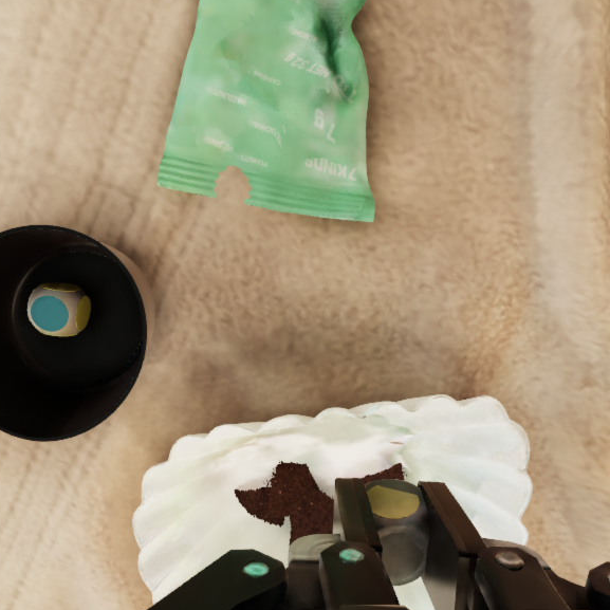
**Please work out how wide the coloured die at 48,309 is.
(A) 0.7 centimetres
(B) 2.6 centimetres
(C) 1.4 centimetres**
(B) 2.6 centimetres

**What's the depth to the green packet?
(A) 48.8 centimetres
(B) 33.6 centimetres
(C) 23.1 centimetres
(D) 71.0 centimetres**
(C) 23.1 centimetres

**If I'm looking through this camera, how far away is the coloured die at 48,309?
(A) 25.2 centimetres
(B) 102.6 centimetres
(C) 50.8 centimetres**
(A) 25.2 centimetres

